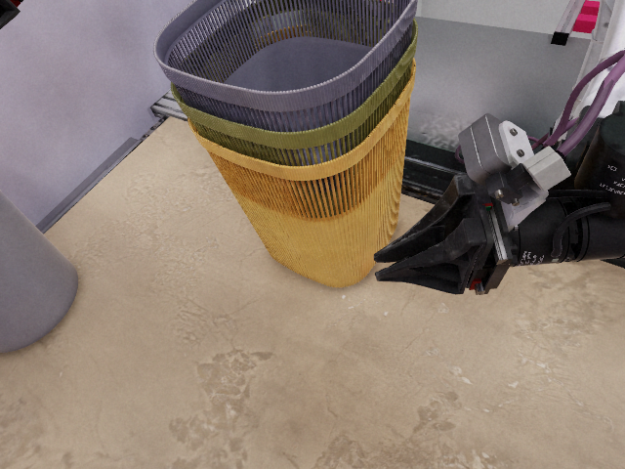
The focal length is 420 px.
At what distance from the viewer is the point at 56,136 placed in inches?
35.37

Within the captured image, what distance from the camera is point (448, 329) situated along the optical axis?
0.614m

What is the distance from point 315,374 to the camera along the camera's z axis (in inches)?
23.96

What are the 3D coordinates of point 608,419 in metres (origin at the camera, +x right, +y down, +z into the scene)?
(0.360, 0.225, 0.517)

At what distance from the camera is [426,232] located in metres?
0.371

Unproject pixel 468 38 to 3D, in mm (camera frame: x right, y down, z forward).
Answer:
(368, -462, 1003)

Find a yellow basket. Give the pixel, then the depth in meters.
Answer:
(326, 248), 0.573 meters

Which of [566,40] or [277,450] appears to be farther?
[566,40]

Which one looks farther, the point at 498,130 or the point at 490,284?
the point at 490,284

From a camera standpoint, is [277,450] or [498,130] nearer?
[498,130]

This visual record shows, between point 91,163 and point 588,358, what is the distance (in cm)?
102.3

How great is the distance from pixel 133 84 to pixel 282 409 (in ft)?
2.716

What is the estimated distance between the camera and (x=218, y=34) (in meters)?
0.528

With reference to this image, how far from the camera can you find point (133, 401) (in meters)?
0.631

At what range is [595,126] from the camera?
1.204 ft

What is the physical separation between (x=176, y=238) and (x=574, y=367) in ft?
2.198

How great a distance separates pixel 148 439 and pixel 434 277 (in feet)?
1.529

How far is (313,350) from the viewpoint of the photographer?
0.630 m

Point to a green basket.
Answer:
[210, 131]

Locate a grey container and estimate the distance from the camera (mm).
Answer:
(323, 87), 357 mm
